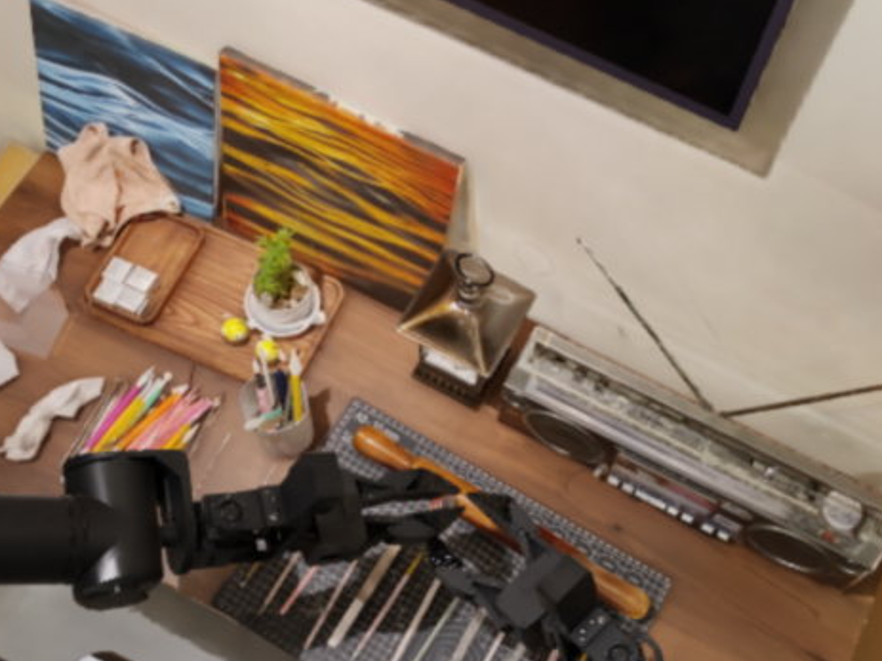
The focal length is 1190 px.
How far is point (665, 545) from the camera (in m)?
1.436
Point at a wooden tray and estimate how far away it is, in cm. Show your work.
Position in the image: (195, 300)
Edges: (165, 349), (218, 228)
Size in pixels = sqrt((218 - 165)^2 + (349 - 228)^2) = 132 px
Actual size ≈ 17.7 cm
Depth = focal length * actual size / size in pixels = 1190 * 17.7 / 132 = 159.6 cm
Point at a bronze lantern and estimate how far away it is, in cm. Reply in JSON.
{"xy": [486, 317], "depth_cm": 132.8}
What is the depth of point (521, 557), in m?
1.413
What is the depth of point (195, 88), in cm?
139.9
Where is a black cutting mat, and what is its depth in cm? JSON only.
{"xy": [296, 633], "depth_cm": 135.7}
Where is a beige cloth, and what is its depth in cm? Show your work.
Position in the image: (113, 191)
Edges: (84, 127), (127, 219)
Size in pixels = sqrt((127 - 84)^2 + (219 - 127)^2) = 102 px
Actual size ≈ 12.5 cm
Depth = focal length * actual size / size in pixels = 1190 * 12.5 / 102 = 145.8 cm
